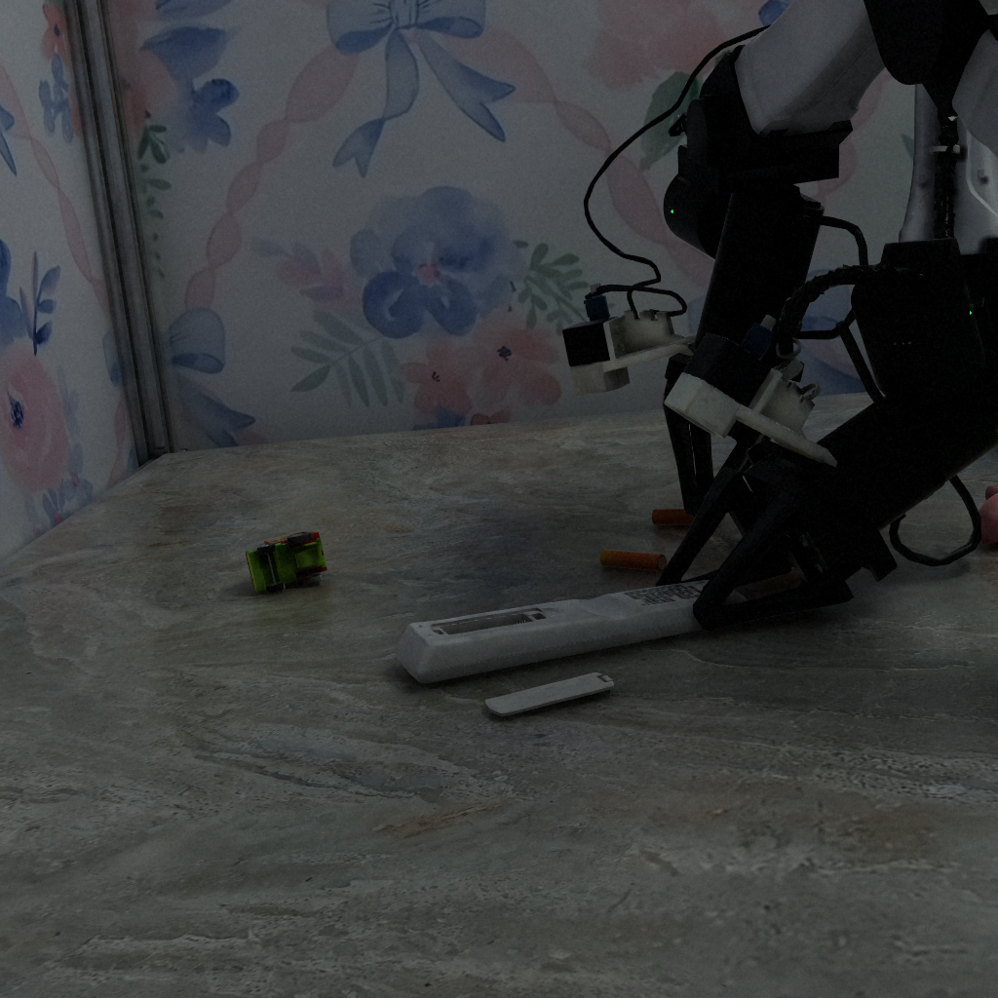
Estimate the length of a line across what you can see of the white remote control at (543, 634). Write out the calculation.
Real size ≈ 15.6 cm
Endpoints: (397, 656), (692, 612)
Size in the image = √((692 − 397)² + (656 − 612)²) = 298 px
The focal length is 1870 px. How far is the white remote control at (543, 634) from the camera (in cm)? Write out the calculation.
Distance from the camera = focal length × real size ÷ size in the image = 1870 × 15.6 ÷ 298 = 97.9 cm
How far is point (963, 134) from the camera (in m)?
1.052
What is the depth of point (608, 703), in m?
0.896
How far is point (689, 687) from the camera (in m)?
0.905
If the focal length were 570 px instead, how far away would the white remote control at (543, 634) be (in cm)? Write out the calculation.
Distance from the camera = focal length × real size ÷ size in the image = 570 × 15.6 ÷ 298 = 29.8 cm
